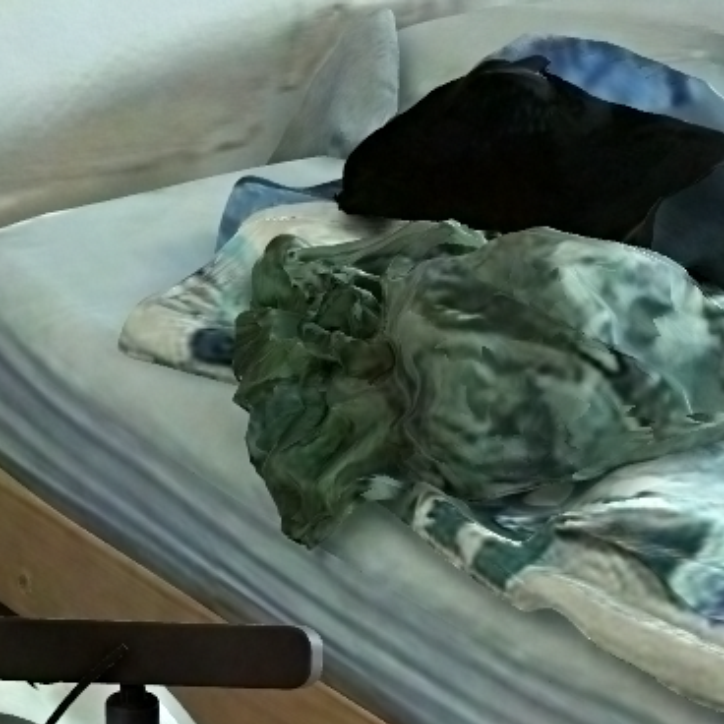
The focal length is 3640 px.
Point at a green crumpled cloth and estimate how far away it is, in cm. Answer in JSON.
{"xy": [652, 376], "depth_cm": 249.8}
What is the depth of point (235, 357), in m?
2.735
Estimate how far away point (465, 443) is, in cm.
248.2
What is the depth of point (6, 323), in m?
2.977
